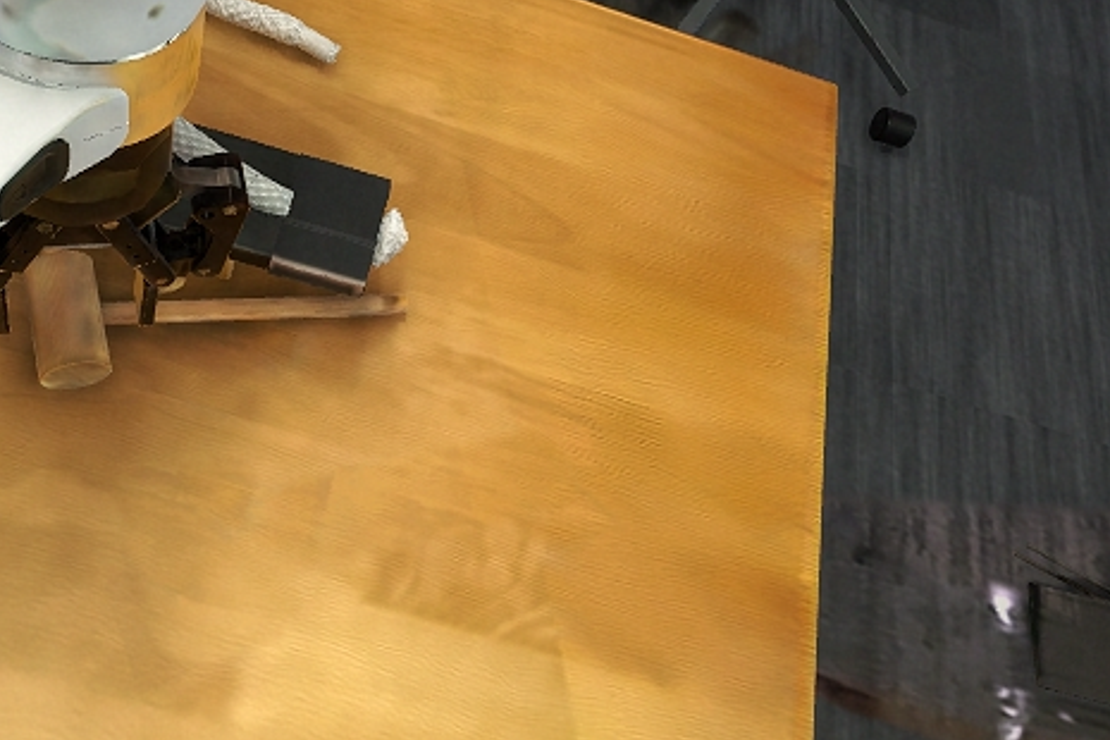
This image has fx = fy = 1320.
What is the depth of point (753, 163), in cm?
84.3
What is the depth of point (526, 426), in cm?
70.5
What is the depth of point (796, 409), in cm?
75.3
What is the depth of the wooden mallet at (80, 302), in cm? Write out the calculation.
Physical size ≈ 6.7 cm
Edges: (73, 251), (93, 383)
Apparent size = √((93 - 73)² + (383 - 251)²) = 134 px
Distance = focal length × physical size / apparent size = 1320 × 6.7 / 134 = 66.0 cm
